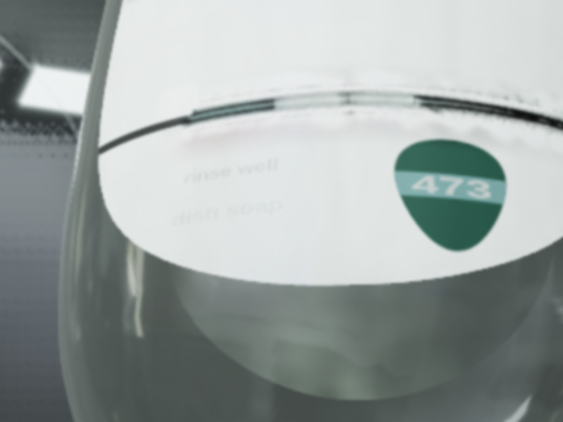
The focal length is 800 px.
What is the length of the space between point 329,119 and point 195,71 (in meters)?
0.022

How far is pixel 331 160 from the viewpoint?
0.098m

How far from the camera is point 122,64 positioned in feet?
0.403

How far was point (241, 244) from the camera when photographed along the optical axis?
0.096 m

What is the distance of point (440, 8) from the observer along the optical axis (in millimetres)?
110

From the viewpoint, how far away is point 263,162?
100 millimetres

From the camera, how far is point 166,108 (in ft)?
0.366

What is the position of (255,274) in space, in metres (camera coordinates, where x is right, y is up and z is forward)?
(-0.003, -0.007, 0.093)

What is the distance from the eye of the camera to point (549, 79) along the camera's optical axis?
10.8 cm

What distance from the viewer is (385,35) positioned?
108mm

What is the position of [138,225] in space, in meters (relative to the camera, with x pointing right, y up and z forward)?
(-0.018, -0.002, 0.104)

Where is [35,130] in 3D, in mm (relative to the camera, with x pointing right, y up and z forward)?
(-50, 17, 172)

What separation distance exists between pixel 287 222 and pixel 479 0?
0.045m

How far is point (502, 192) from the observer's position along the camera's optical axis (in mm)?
97
